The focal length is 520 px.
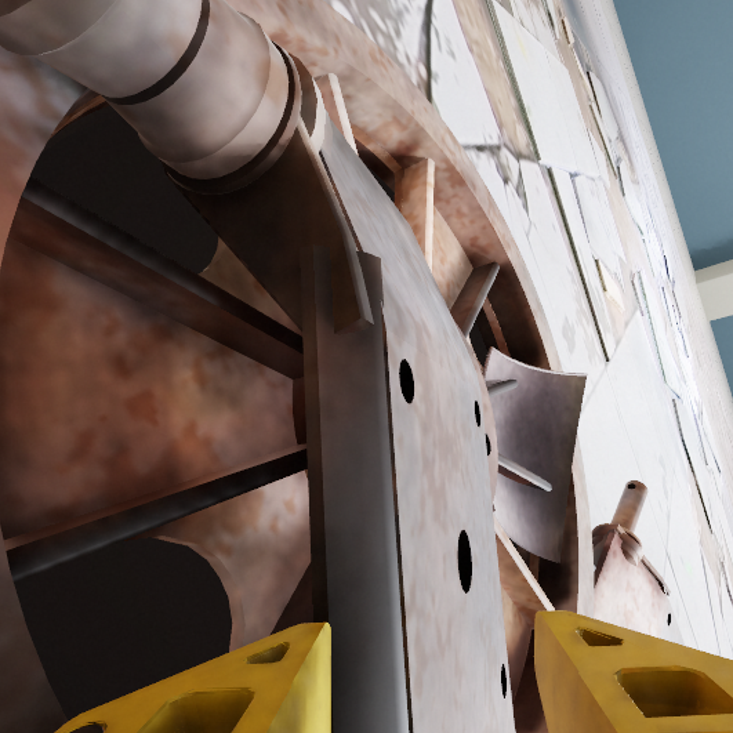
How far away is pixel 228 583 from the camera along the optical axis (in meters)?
0.129

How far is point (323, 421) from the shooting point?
0.096 meters

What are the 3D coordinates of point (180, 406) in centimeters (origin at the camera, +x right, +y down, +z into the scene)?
(-4.4, 1.0, 12.9)

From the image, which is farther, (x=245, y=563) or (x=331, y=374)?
(x=245, y=563)

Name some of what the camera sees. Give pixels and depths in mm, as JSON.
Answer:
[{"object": "rusty metal bracket", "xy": [421, 383], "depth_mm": 124}]

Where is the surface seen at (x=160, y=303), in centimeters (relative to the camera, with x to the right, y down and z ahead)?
(-4.8, -1.5, 12.8)

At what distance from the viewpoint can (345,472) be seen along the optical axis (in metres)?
0.095

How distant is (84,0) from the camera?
7.7 cm

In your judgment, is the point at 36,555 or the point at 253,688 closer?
the point at 253,688

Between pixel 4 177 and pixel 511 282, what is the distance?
9.35 inches

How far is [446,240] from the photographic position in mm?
270

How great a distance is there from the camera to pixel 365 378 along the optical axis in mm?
101

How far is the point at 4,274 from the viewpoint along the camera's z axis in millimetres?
109

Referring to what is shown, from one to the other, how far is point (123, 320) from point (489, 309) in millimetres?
215

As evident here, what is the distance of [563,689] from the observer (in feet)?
0.228

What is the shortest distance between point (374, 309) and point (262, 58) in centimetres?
5.3

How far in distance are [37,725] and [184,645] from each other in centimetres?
6.7

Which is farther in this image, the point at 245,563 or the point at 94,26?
the point at 245,563
